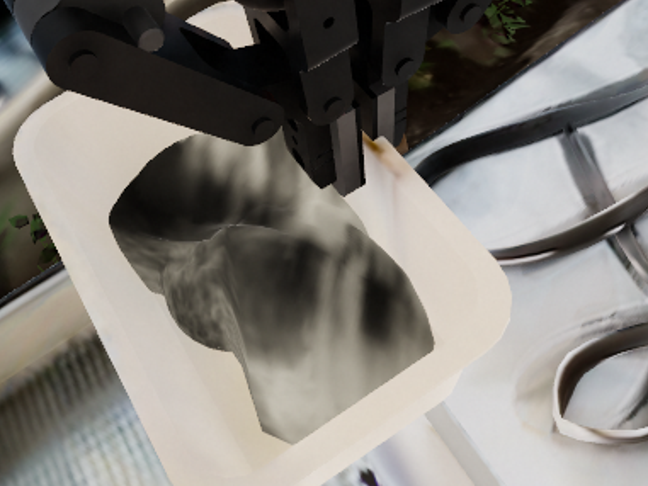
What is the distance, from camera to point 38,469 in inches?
15.98

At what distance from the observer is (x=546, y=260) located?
16.39 inches

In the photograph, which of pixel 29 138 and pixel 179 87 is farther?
pixel 29 138

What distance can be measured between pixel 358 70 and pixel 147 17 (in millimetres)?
67

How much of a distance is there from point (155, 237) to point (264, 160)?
43 mm

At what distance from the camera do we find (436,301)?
0.21 m

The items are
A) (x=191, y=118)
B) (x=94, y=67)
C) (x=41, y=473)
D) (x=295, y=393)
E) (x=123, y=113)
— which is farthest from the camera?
(x=41, y=473)

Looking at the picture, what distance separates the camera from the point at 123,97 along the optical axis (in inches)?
5.13

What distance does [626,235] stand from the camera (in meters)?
0.42

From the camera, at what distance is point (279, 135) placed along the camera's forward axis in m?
0.24

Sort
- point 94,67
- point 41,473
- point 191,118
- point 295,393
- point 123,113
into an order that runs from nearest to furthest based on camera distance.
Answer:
point 94,67, point 191,118, point 295,393, point 123,113, point 41,473

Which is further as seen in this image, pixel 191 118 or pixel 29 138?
pixel 29 138

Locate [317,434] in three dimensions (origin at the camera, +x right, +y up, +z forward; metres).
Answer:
(-0.002, -0.040, 0.160)

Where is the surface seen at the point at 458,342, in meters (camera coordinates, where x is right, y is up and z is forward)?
(0.029, -0.021, 0.164)

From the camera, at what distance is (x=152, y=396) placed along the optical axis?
0.17 meters

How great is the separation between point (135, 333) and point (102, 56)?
0.08m

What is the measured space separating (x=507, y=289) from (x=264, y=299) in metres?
0.07

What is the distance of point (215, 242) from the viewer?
21.7cm

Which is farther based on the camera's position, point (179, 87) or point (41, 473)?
point (41, 473)

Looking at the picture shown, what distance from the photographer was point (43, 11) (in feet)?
0.39

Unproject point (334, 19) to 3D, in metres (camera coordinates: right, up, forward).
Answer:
(0.002, 0.042, 0.139)

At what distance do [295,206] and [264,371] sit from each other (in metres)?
0.05

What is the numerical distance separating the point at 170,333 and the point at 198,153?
0.193 ft
